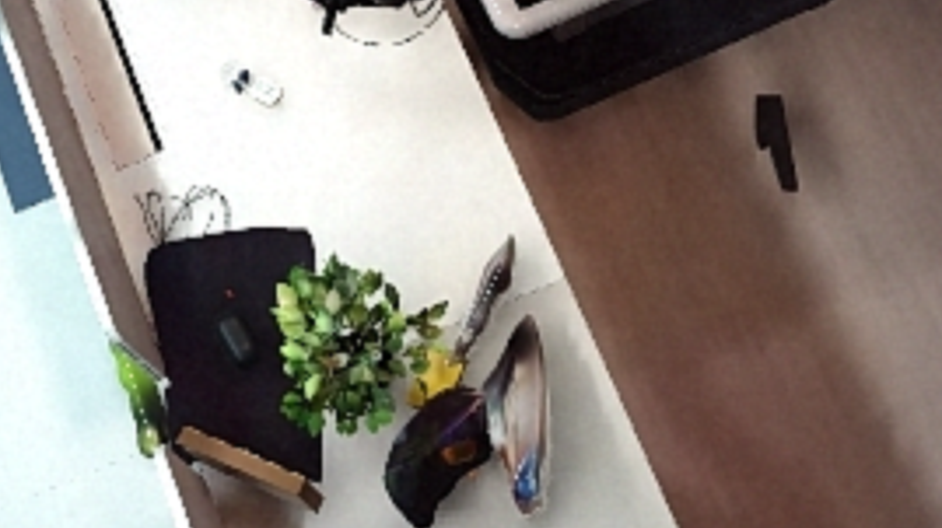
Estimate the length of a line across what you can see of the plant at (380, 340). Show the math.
Actual size ≈ 25.3 cm
Edge pixels: (280, 348), (437, 337)
Size in pixels = sqrt((437 - 280)^2 + (348 - 337)^2) = 157 px
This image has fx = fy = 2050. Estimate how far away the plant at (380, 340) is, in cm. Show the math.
Depth = focal length * actual size / size in pixels = 2050 * 25.3 / 157 = 330.4 cm
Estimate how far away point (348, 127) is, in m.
3.663
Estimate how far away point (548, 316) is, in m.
3.464
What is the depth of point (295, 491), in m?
3.305
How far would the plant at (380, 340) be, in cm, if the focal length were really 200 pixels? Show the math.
Depth = focal length * actual size / size in pixels = 200 * 25.3 / 157 = 32.2 cm
